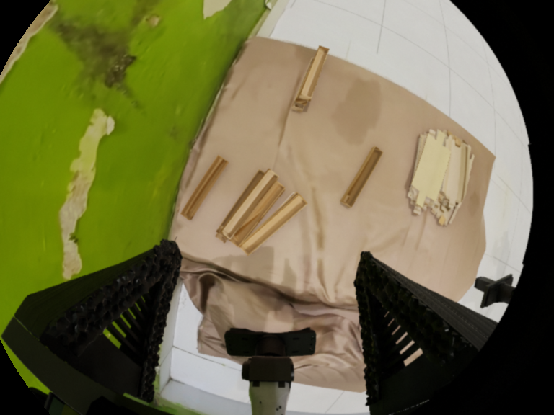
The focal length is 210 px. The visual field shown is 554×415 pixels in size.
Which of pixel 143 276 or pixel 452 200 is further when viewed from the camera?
pixel 452 200

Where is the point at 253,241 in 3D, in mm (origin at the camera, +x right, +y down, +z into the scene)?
(-41, 60, 363)

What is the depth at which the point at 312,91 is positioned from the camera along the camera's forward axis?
35.5 centimetres

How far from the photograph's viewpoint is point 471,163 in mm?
395

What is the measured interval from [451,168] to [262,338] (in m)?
0.575

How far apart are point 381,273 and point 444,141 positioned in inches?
20.29

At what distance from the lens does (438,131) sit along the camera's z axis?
393mm

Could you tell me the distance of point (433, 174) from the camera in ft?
1.210

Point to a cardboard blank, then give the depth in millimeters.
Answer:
(432, 150), 366 millimeters

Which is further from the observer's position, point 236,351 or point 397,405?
point 236,351

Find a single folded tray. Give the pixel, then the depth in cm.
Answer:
[195,197], 39.1 cm

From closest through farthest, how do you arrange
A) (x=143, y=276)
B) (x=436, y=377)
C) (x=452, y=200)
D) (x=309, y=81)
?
(x=436, y=377) < (x=143, y=276) < (x=309, y=81) < (x=452, y=200)

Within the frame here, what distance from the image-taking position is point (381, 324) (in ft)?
0.243

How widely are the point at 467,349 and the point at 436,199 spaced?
17.80 inches

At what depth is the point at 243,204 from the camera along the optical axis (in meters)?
0.361

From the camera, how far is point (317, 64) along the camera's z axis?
0.352m

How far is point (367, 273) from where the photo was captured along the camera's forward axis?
87 mm

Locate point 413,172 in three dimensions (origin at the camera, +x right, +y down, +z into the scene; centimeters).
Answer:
(29.5, -7.5, 38.7)

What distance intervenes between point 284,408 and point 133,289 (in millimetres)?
300
